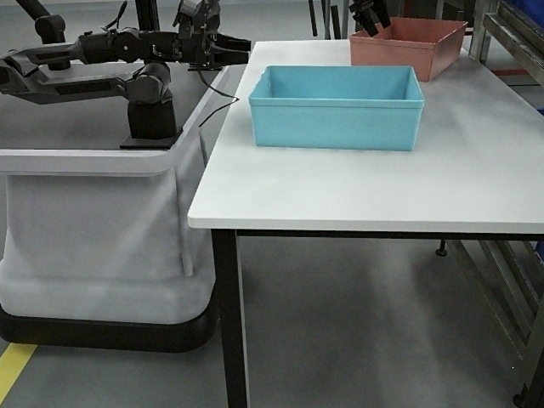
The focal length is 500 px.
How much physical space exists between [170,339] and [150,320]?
0.252ft

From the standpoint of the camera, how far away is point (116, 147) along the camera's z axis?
3.340 ft

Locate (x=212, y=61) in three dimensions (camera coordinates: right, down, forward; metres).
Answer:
(-0.108, -0.260, 0.910)

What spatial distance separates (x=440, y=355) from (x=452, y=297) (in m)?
0.273

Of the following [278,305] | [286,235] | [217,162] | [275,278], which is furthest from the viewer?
[275,278]

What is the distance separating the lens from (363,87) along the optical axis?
3.683 feet

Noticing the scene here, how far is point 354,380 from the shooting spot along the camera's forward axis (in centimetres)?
138.0

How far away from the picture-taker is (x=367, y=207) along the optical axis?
0.773 meters

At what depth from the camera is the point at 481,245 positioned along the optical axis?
1498 millimetres

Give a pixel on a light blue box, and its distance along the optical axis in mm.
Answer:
(348, 116), 926 mm

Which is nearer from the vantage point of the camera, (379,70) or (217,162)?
(217,162)

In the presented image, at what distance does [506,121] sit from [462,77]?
331 millimetres

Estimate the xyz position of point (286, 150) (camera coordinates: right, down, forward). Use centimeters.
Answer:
(2.8, -10.2, 96.7)

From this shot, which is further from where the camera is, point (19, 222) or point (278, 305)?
point (278, 305)

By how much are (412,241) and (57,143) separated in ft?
4.527

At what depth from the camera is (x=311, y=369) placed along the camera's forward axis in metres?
1.415

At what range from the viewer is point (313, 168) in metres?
0.896

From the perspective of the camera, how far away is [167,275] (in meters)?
1.344
